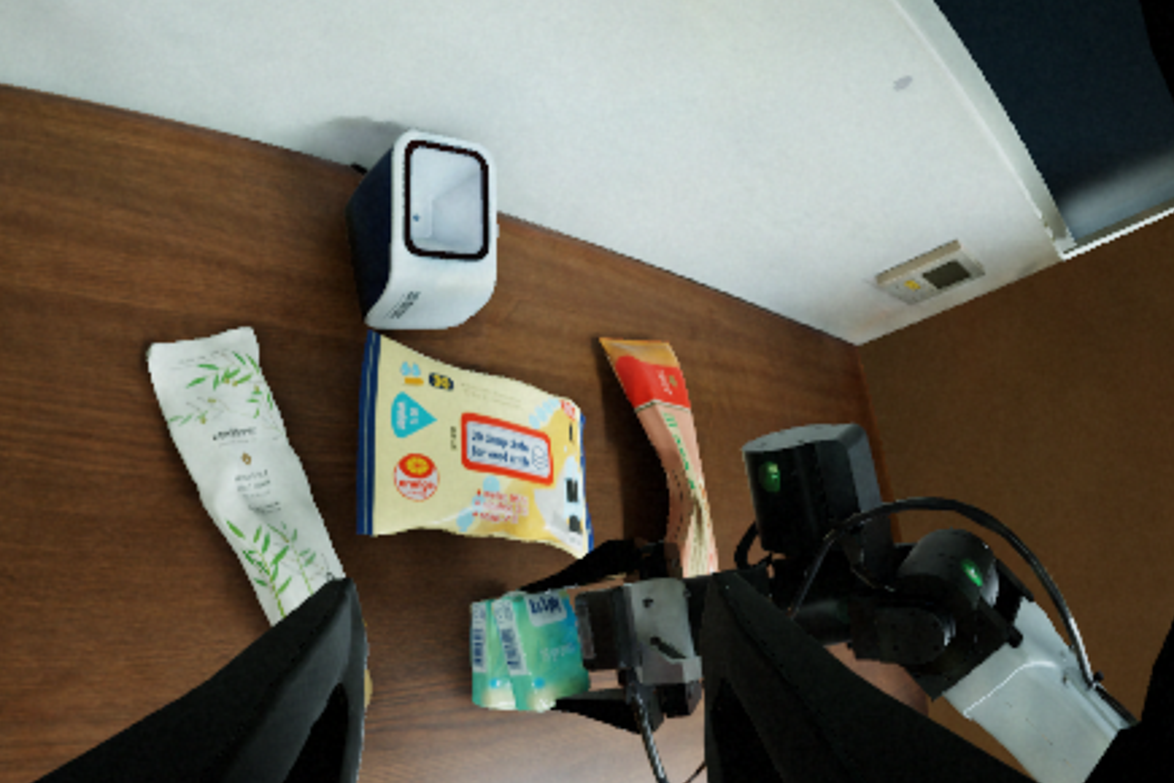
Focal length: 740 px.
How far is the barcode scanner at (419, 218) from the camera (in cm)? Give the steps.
True span: about 13.9 cm
Edges: (419, 132), (419, 329)
Span in pixels = 329 - 132 = 197 px
Distance = focal length * true span / span in pixels = 740 * 13.9 / 197 = 52.2 cm
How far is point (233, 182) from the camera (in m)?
0.46
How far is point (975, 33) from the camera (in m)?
0.47
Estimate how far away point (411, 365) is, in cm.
47.9
